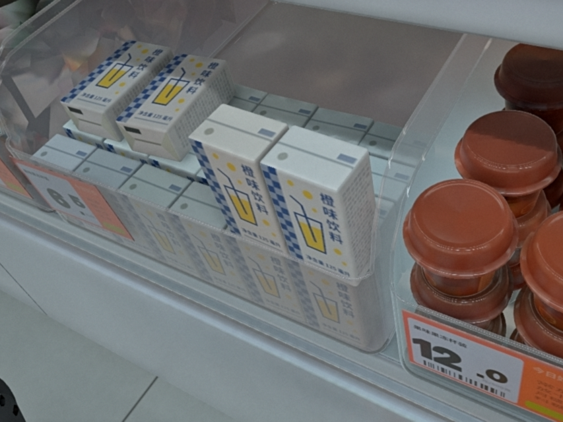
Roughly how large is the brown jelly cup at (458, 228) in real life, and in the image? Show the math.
True size ≈ 5.9 cm
Edges: (429, 186), (492, 278)
Size in the image = √((492 − 429)² + (278 − 186)²) = 112 px
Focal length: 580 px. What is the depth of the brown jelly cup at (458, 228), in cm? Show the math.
Distance from the camera = focal length × true size ÷ size in the image = 580 × 5.9 ÷ 112 = 30.6 cm
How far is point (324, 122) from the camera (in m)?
0.452
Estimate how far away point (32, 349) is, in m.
0.966
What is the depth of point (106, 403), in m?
0.883
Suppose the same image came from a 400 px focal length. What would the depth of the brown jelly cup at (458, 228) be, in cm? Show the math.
Distance from the camera = focal length × true size ÷ size in the image = 400 × 5.9 ÷ 112 = 21.1 cm
